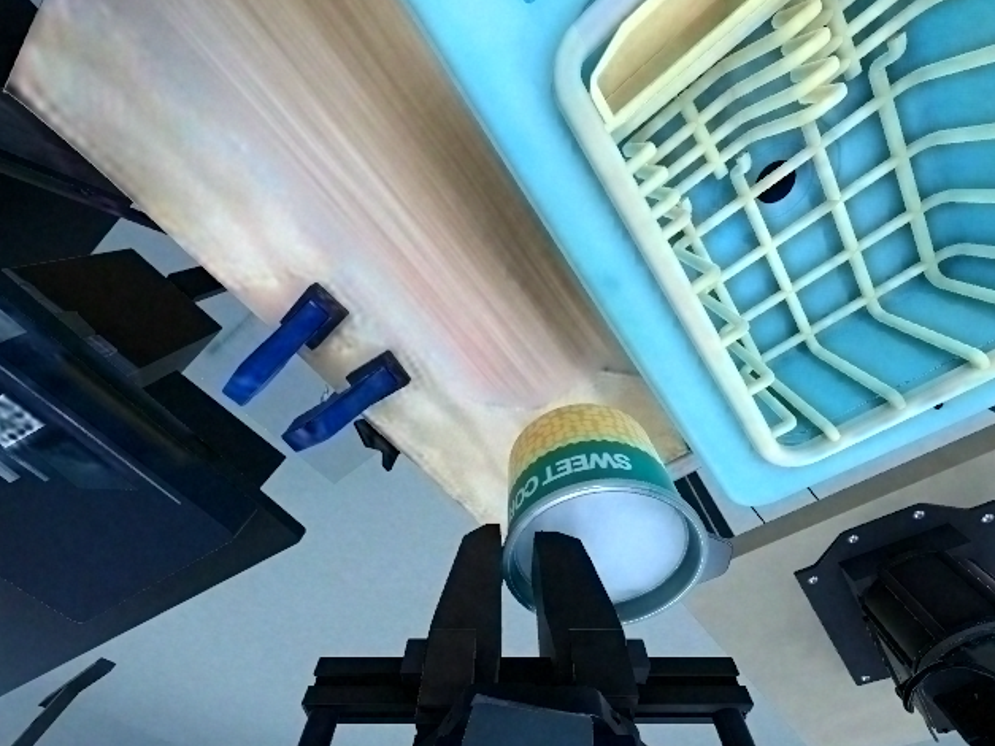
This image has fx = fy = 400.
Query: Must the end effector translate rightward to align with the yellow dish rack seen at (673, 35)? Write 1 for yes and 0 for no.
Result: 1
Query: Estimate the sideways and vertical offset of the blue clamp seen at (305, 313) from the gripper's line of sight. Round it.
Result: 0.11 m left, then 0.04 m up
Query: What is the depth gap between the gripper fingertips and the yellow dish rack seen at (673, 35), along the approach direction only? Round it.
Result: 0.09 m
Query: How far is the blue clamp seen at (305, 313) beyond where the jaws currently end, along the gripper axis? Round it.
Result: 0.13 m
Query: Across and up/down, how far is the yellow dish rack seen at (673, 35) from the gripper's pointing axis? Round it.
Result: 0.05 m right, then 0.15 m up
